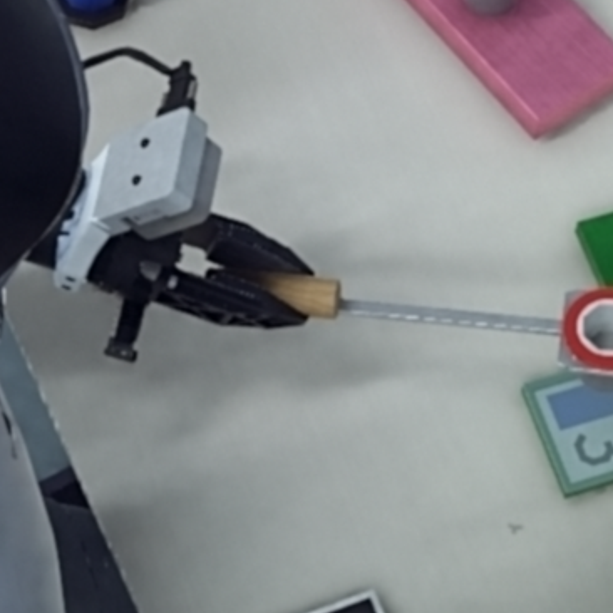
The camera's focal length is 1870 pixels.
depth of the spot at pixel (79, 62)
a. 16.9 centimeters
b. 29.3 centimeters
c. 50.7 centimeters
c.
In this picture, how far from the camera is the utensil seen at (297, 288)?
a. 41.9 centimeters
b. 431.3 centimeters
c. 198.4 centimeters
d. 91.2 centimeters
d.
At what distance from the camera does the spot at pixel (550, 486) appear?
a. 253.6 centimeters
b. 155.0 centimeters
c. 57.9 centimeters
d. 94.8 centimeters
d.
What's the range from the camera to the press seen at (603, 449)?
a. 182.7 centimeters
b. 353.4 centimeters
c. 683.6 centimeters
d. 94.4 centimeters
d.
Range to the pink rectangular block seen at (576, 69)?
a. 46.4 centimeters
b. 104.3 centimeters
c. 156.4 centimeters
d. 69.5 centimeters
b.
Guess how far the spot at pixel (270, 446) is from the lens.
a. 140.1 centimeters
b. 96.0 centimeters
b.
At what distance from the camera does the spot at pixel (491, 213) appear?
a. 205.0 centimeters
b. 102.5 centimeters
b.
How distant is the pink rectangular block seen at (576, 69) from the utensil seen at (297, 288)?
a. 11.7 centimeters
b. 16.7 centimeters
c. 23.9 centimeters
c.
